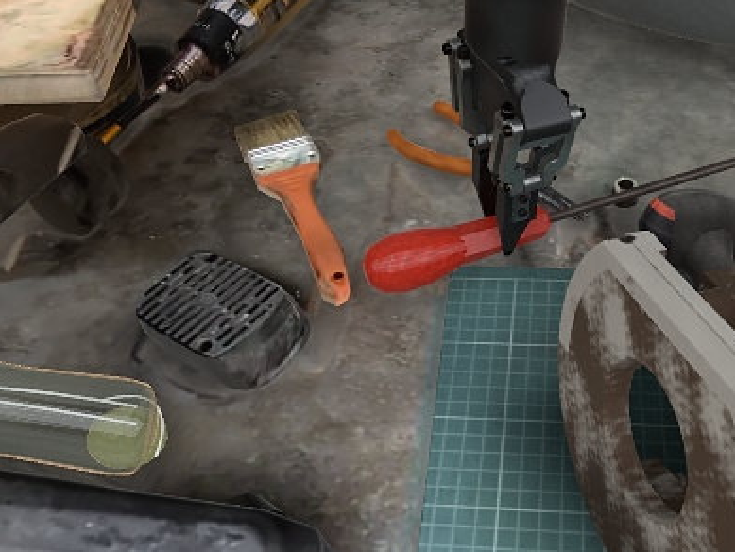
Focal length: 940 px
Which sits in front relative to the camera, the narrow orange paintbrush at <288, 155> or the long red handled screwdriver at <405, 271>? long red handled screwdriver
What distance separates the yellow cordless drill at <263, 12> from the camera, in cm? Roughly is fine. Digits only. 77
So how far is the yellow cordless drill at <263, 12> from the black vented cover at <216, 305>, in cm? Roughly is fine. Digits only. 31
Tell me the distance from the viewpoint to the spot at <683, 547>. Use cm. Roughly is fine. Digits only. 38
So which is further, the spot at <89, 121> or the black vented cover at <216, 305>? spot at <89, 121>
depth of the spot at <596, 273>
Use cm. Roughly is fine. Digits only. 42
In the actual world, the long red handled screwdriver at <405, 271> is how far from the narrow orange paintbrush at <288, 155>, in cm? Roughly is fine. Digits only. 19
